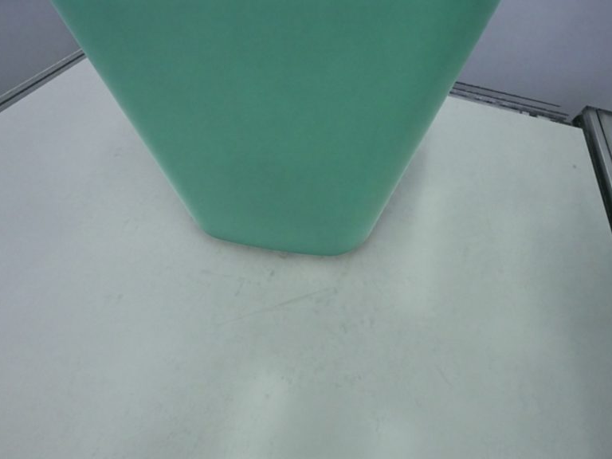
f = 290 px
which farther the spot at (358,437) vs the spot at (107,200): The spot at (107,200)
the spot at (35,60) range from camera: 39 cm
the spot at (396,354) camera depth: 22 cm
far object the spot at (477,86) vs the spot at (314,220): The spot at (477,86)
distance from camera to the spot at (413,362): 22 cm
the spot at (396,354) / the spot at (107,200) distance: 30 cm
